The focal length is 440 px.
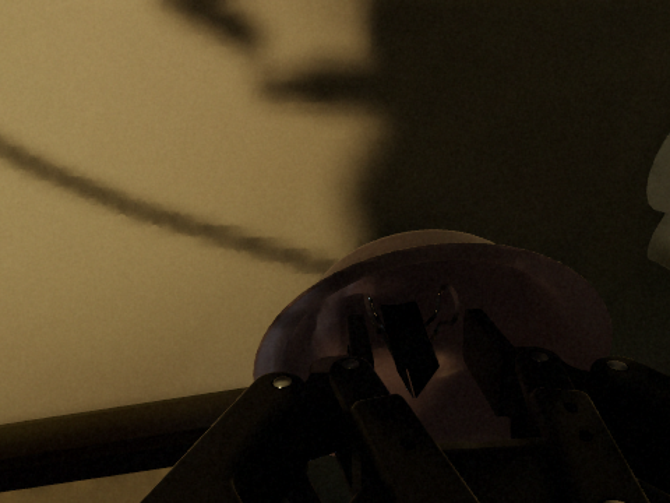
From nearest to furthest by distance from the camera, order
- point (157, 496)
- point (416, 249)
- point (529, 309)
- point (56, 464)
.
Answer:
point (157, 496)
point (416, 249)
point (529, 309)
point (56, 464)

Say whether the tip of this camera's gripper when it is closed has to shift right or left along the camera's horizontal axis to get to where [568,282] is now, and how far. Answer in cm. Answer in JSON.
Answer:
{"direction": "right", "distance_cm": 3.6}

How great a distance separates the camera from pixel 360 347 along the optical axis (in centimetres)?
13.6

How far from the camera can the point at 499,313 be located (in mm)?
176

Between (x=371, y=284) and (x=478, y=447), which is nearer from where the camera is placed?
(x=478, y=447)

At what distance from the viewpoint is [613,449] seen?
0.258 feet

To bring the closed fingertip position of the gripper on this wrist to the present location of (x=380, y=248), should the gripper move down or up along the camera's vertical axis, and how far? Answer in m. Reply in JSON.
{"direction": "up", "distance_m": 0.032}

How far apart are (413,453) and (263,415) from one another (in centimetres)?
3.7

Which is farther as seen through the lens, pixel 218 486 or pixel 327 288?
pixel 327 288

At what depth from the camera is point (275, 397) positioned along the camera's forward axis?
4.23 inches

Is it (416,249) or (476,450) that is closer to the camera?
(476,450)

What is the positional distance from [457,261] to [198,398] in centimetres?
14.3

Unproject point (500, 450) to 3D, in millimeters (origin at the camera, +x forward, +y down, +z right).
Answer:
(89, 41, 34)

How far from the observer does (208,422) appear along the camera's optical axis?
23.3 cm

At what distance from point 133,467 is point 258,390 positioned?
0.201 m

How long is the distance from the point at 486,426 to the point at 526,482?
106 millimetres

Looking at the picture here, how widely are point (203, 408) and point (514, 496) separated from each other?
0.180m

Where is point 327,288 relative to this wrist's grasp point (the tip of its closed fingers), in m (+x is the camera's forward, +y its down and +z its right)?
(-0.046, -0.021, -0.032)

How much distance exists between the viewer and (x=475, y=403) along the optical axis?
0.604 feet

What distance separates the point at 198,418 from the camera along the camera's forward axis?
0.230 m

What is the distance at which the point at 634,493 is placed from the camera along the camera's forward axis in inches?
2.71

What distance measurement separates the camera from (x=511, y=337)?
17.7 centimetres

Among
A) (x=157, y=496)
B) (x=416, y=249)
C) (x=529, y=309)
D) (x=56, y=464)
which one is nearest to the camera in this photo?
(x=157, y=496)

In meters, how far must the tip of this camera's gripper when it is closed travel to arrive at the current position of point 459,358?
0.038

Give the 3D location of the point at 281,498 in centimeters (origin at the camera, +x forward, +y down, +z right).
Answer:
(10.9, 6.1, -1.3)

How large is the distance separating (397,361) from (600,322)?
67 mm

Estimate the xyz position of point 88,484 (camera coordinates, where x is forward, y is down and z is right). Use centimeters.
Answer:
(20.6, 10.7, -11.2)
